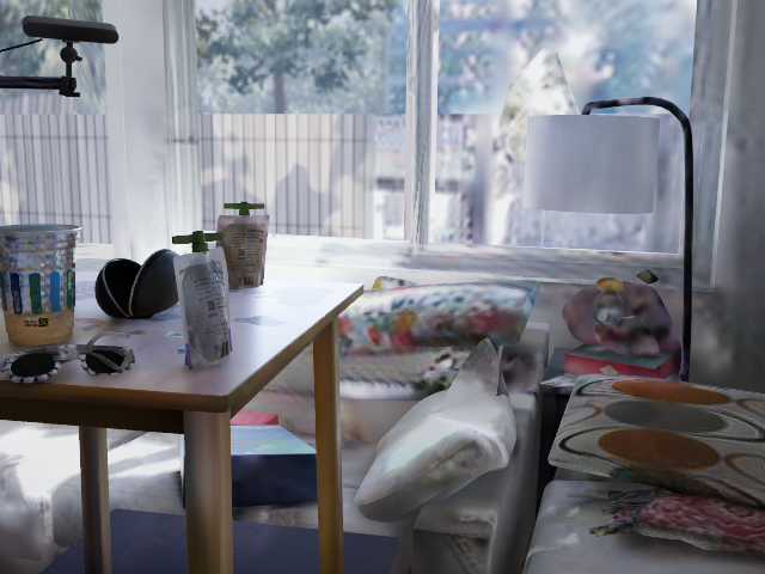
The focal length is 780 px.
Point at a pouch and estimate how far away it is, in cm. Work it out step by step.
Location: (210, 336)
Endpoints: (198, 252), (211, 365)
Apparent size = sqrt((211 - 198)^2 + (365 - 252)^2) = 114 px
Actual size: about 11.2 cm
Depth = focal length * actual size / apparent size = 780 * 11.2 / 114 = 76.6 cm
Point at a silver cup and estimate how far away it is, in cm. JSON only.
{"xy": [48, 299], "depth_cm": 82.9}
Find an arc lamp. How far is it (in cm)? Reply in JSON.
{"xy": [614, 163], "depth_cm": 200.6}
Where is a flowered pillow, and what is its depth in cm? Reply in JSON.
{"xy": [489, 309], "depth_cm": 212.5}
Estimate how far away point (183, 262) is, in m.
0.746
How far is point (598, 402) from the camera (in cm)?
179.0
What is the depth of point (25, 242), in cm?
80.4
